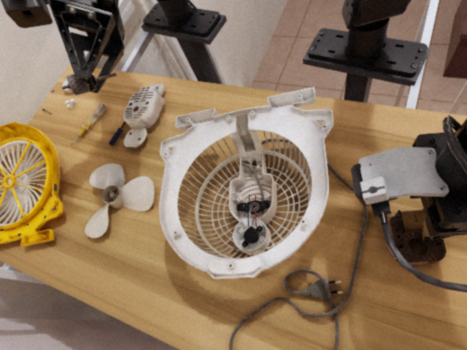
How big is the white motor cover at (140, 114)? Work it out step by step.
Real span ~ 14.0 cm
Opposite edges: (126, 147), (154, 84)
Span in the image = sqrt((154 - 126)**2 + (147 - 84)**2) = 69 px
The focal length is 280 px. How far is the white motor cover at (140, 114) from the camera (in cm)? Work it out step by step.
Distance = focal length * real span / span in the image = 280 * 14.0 / 69 = 56.8 cm
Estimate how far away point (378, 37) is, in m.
0.470
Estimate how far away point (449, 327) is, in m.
0.354
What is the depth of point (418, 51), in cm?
50.2
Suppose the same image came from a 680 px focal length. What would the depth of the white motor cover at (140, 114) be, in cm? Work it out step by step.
Distance = focal length * real span / span in the image = 680 * 14.0 / 69 = 138.0 cm
